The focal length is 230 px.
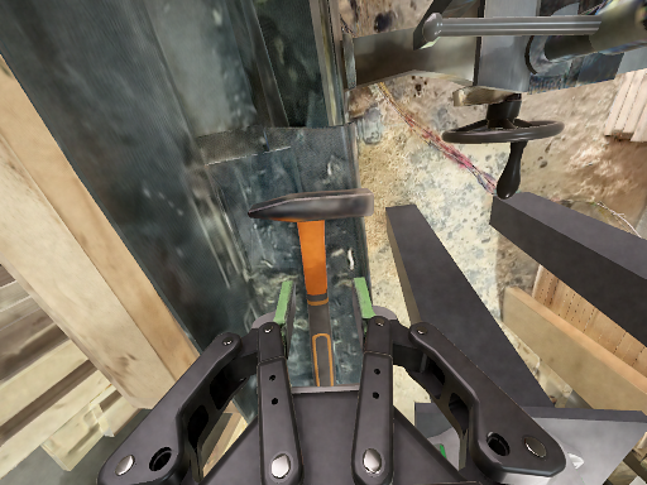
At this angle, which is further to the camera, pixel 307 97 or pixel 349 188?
pixel 307 97

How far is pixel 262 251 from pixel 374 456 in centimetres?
18.4

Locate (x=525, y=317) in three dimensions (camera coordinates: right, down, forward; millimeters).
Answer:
(966, 360, 1111)

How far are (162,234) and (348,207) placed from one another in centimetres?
12.7

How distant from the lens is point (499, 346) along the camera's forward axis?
40.4 centimetres

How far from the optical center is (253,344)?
115mm

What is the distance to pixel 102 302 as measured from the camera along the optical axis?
202 millimetres

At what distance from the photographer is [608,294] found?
21.93 inches

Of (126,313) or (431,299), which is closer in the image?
(126,313)

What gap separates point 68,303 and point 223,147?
0.652 ft

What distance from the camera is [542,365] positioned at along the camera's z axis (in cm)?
138.6

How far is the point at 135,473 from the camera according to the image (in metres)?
0.07

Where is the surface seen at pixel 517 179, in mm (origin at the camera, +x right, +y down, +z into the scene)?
(301, -97, 360)

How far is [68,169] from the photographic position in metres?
0.17

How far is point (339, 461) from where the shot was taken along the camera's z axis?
0.07 m

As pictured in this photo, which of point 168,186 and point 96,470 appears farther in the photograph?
point 96,470

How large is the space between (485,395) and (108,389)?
1748 millimetres

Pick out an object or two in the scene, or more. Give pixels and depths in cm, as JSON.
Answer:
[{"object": "loose light board", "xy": [569, 350], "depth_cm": 91.6}, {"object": "black handwheel", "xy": [497, 125], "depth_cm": 38.3}, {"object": "plank", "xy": [634, 111], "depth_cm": 77.5}]
